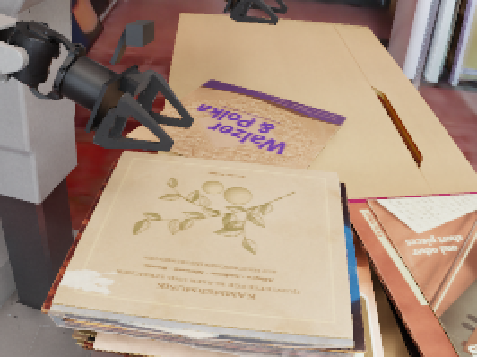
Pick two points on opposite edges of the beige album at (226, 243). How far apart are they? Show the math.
Actual span ≈ 31.2 cm
Endpoints: (86, 228), (345, 257)
Span in the image = √((345 − 86)² + (257 − 228)²) = 261 px
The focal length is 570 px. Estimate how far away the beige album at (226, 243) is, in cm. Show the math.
Depth = focal length × actual span ÷ span in the image = 570 × 31.2 ÷ 261 = 68.1 cm
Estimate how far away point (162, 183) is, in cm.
75.5
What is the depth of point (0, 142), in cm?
99.7
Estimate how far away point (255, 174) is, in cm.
79.0
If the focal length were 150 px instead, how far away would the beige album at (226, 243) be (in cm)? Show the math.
Depth = focal length × actual span ÷ span in the image = 150 × 31.2 ÷ 261 = 17.9 cm
